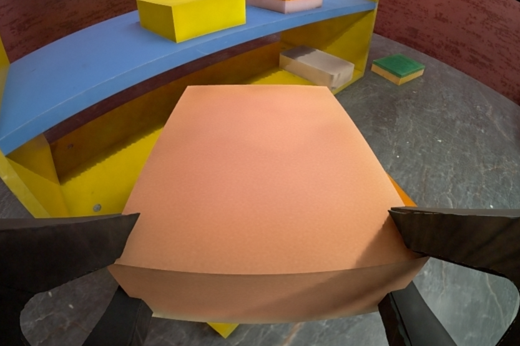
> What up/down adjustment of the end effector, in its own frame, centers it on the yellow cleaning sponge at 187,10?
10.3 cm up
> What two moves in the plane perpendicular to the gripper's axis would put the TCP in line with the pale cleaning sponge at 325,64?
10.7 cm right, then 8.4 cm up
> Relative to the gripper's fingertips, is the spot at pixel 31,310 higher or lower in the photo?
lower
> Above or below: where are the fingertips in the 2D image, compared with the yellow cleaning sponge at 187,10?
below
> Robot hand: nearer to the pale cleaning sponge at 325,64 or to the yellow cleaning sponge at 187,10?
yellow cleaning sponge
